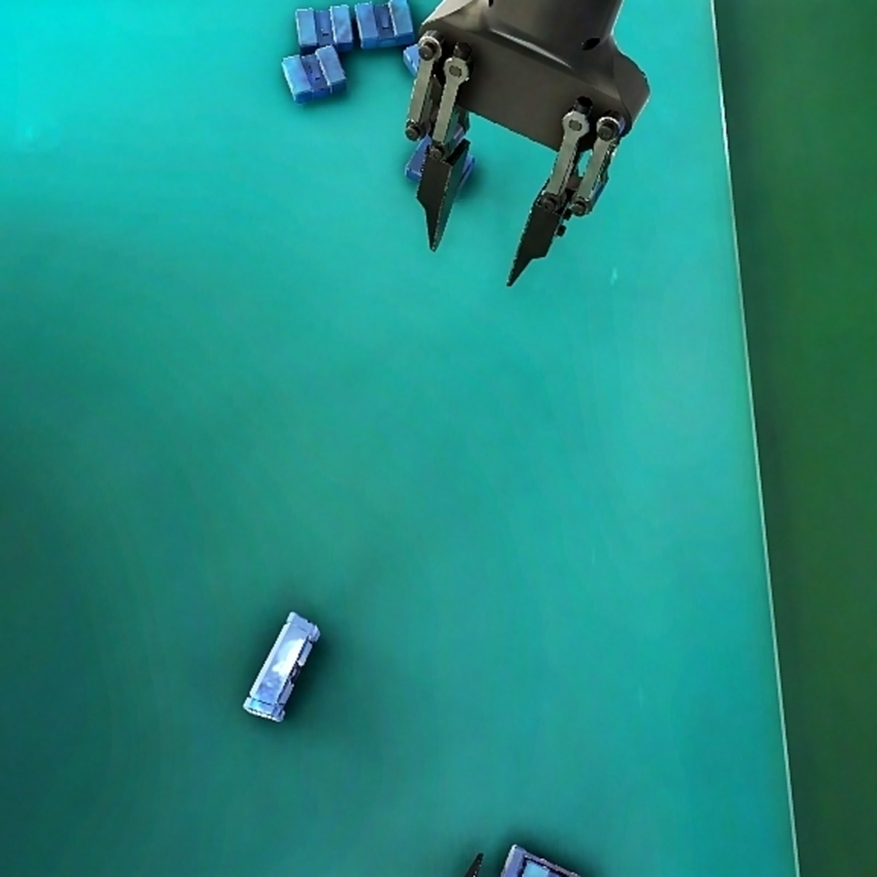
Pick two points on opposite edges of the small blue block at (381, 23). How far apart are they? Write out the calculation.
Physical size ≈ 3.0 cm
Opposite edges: (358, 27), (412, 20)
Apparent size = sqrt((412 - 358)^2 + (27 - 20)^2) = 54 px
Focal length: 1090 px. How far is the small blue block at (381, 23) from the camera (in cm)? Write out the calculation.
Distance = focal length * physical size / apparent size = 1090 * 3.0 / 54 = 60.6 cm
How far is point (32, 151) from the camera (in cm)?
57.2
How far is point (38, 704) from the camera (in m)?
0.488
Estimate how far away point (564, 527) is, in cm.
52.2
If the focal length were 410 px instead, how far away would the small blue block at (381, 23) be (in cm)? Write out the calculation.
Distance = focal length * physical size / apparent size = 410 * 3.0 / 54 = 22.8 cm
